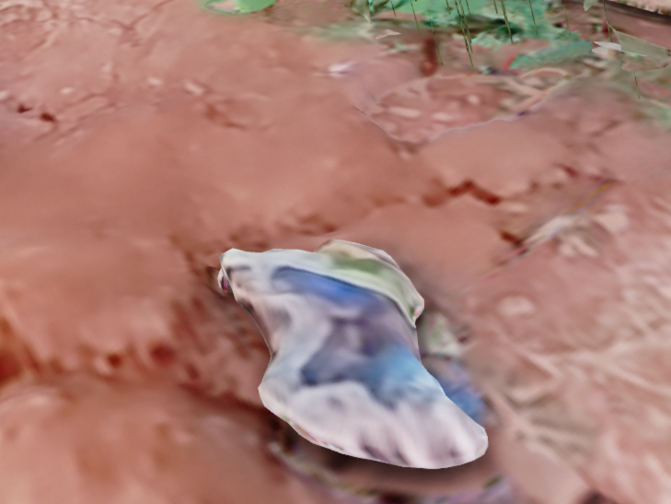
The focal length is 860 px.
### Need to know the nearer one: point (563, 346) or point (557, 20).
point (563, 346)

### How far off is the crumpled wrapper at pixel (324, 351) from whoever took this picture (centimetres)? Leave out the unit.
26.5

### Range to point (392, 326) (centimetres)? Leave out the unit.
28.0

### Find the depth of point (20, 56). I need it in centimetres. Leave out the unit.
44.0

### What's the spatial distance between point (392, 326) and the crumpled wrapper at pixel (324, 351) (centimetres)? Leave out the unit.
2.7

